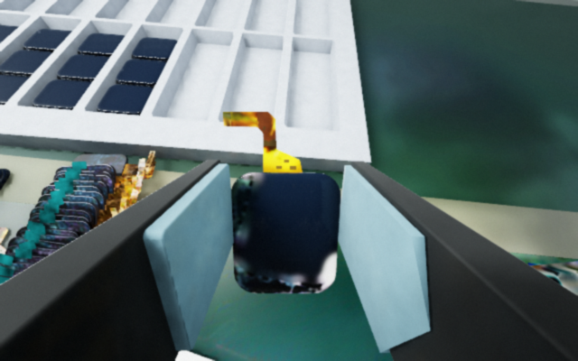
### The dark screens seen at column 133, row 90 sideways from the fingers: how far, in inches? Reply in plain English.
From here, 6.2 inches left.

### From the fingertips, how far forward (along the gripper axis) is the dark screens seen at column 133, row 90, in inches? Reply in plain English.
Approximately 6.5 inches.

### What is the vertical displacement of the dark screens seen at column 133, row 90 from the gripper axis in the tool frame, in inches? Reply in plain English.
A correction of 1.7 inches up.

